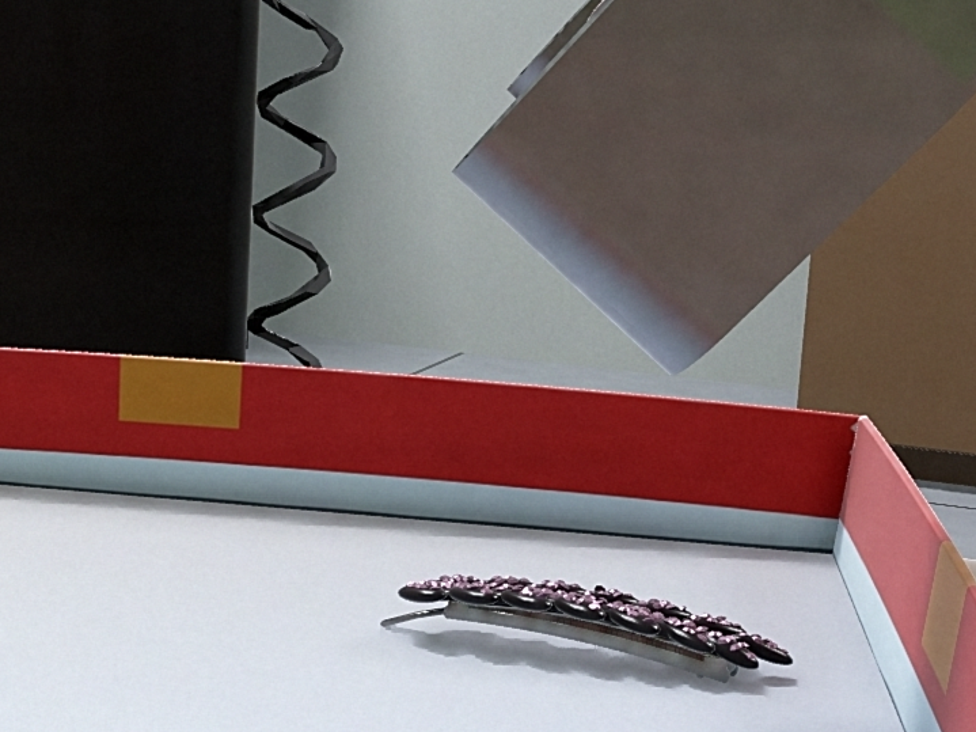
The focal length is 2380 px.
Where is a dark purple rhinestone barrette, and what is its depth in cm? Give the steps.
Location: (694, 647)
Opposite edges: (398, 590), (789, 655)
Size in the image = √((789 − 398)² + (655 − 590)²) = 396 px
Actual size ≈ 6.4 cm
Distance = focal length × actual size ÷ size in the image = 2380 × 6.4 ÷ 396 = 38.5 cm
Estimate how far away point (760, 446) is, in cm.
47.5
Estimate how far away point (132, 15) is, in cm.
94.2
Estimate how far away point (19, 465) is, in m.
0.49
